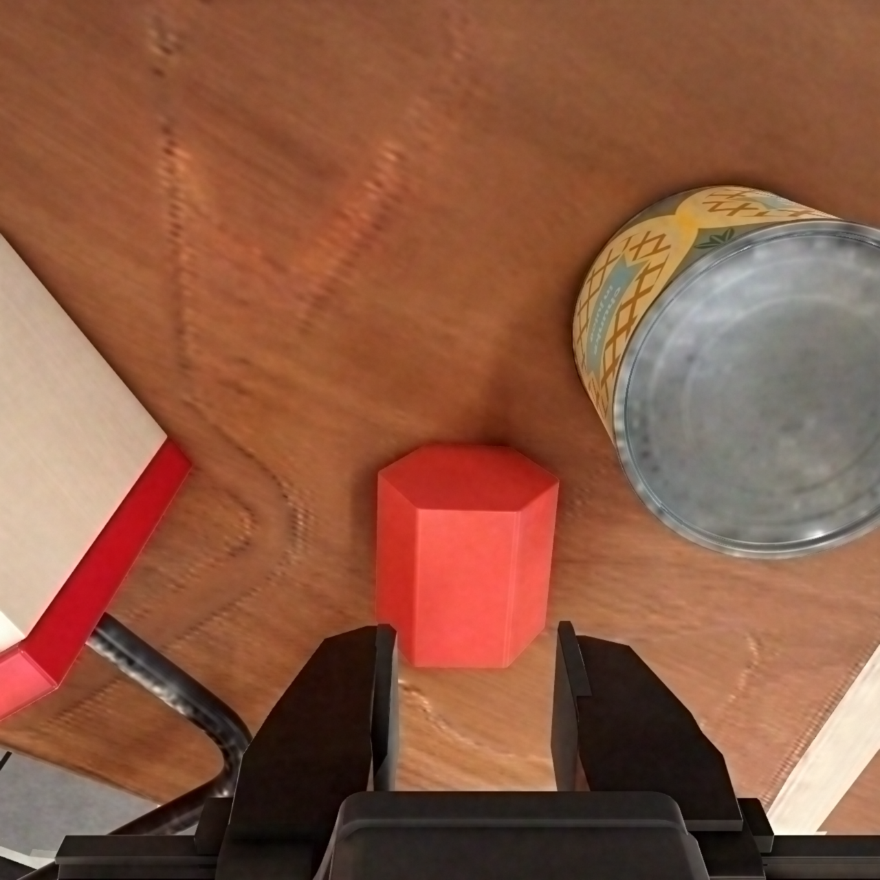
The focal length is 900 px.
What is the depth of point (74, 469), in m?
0.178
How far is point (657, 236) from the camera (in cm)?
18.0
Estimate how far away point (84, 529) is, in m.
0.171
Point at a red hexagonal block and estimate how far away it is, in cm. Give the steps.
Position in the image: (467, 607)
Endpoints: (463, 667), (469, 445)
Apparent size = sqrt((469 - 463)^2 + (667 - 445)^2) = 222 px
True size: about 5.2 cm
Depth = focal length * true size / apparent size = 900 * 5.2 / 222 = 21.1 cm
